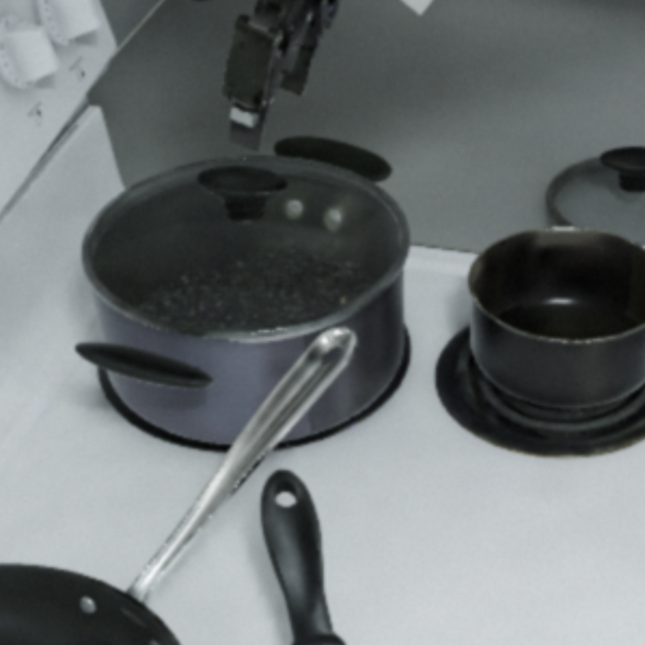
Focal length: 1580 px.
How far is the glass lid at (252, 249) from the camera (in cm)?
110.3
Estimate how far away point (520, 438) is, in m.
1.15
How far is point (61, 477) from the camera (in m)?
1.11
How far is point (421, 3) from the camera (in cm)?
92.5
